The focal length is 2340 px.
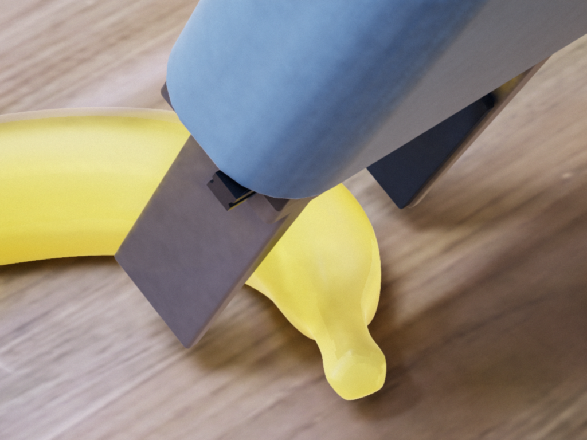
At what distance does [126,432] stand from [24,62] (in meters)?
0.19

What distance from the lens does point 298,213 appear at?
0.52m

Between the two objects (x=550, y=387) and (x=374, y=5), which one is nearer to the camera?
(x=374, y=5)

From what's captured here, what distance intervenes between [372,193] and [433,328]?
66 mm

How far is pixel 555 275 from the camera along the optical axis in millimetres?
605

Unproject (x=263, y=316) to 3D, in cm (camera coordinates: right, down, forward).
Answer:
(-0.8, 2.5, 59.6)

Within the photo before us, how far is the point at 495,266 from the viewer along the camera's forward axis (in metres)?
0.61

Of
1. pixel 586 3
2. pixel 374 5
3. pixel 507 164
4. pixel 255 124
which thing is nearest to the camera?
pixel 374 5

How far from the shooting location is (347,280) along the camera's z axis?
1.852 feet

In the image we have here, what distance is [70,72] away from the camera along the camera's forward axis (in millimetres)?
710

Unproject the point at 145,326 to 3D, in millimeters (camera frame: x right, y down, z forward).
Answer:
(-38, 27, 595)

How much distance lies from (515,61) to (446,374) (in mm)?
107

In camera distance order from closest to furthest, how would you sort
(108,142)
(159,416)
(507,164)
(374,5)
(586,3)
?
(374,5), (586,3), (159,416), (108,142), (507,164)

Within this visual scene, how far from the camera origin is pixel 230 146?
18.16 inches

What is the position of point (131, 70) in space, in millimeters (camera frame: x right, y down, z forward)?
(-49, -46, 709)

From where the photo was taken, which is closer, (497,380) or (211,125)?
(211,125)

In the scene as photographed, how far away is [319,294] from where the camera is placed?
22.13 inches

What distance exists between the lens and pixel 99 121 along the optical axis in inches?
23.77

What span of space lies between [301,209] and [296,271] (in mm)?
54

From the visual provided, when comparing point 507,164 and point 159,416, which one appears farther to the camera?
point 507,164

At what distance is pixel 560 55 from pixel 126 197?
0.17 m

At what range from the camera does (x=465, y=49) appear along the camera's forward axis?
1.453ft
